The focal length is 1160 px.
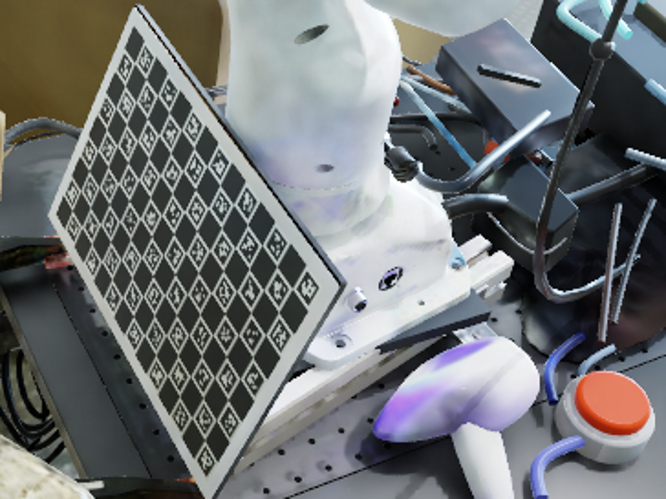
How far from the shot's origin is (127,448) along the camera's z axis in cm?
81.9

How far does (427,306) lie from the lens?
887 millimetres

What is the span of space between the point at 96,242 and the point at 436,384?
0.280 metres

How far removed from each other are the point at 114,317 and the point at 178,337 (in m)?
0.086

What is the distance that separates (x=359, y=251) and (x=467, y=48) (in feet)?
1.120

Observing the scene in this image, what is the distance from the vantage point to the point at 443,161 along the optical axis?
111.3 centimetres

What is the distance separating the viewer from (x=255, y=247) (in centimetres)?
73.6

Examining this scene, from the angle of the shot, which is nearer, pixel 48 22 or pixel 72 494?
pixel 72 494

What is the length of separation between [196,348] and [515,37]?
49.4 centimetres

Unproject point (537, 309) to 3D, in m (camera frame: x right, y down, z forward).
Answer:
(0.169, 0.050, 0.968)

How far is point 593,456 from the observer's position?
34.50 inches

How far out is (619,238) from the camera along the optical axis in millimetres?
1046

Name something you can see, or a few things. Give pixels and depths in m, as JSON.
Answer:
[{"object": "calibration board", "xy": [187, 234], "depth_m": 0.793}]

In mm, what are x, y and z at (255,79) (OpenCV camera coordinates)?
(-48, -105, 720)

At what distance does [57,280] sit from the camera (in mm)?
923

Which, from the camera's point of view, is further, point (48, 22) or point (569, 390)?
point (48, 22)

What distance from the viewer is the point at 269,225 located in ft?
2.379
